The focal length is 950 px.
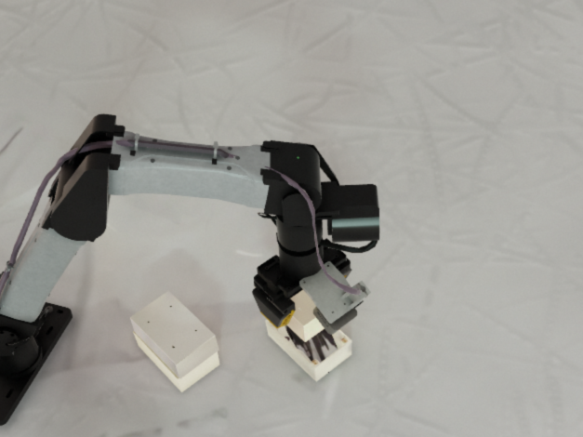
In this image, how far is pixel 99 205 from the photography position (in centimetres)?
109.2

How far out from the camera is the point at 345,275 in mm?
1286

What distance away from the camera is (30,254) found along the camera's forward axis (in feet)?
3.90

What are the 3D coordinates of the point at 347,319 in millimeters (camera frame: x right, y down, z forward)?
(71, 128, 1208)

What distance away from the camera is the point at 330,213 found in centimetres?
113.8

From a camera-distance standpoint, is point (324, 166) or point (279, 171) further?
point (324, 166)

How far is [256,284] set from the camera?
1256mm

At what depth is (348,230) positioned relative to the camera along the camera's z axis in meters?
1.16

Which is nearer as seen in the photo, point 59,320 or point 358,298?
point 358,298

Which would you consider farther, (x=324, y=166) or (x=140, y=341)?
(x=140, y=341)

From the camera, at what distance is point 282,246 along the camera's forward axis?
1.20 meters

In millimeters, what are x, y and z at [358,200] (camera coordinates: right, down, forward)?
(80, -22, 1146)

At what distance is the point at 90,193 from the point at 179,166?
103 mm

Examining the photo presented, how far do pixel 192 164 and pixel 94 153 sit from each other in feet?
0.35

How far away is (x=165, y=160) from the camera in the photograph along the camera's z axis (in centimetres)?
108.2

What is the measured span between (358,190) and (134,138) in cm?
27.3

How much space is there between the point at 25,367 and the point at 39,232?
0.921ft
